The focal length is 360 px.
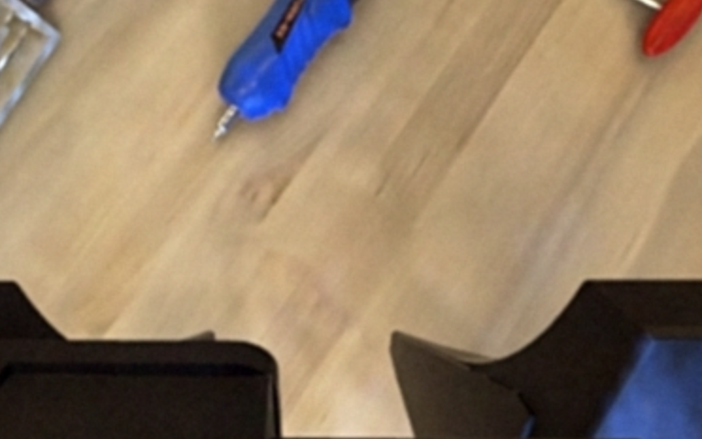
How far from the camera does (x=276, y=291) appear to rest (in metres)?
0.263

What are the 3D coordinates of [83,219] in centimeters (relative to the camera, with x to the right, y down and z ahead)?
(-19.9, -0.1, 24.1)

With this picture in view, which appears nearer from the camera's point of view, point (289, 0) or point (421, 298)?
point (289, 0)

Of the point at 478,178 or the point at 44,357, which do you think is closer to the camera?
the point at 44,357

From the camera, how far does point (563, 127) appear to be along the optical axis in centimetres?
30.0

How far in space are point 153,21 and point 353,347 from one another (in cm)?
29.2

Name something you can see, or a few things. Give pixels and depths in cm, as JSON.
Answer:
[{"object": "red oval disc", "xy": [670, 32], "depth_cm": 29.7}]

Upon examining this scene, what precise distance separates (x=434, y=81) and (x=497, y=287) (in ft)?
0.525

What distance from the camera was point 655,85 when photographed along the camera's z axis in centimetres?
31.2

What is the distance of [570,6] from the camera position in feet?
0.998

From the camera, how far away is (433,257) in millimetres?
281

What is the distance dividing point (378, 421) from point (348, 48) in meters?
0.274

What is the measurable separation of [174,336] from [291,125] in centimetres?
17.5

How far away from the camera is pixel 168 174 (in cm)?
25.2

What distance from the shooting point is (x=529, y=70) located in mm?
297

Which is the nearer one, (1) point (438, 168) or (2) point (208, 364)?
(2) point (208, 364)

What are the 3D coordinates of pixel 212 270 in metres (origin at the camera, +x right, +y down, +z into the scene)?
(-0.104, 0.035, 0.256)

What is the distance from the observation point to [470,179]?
0.943 feet
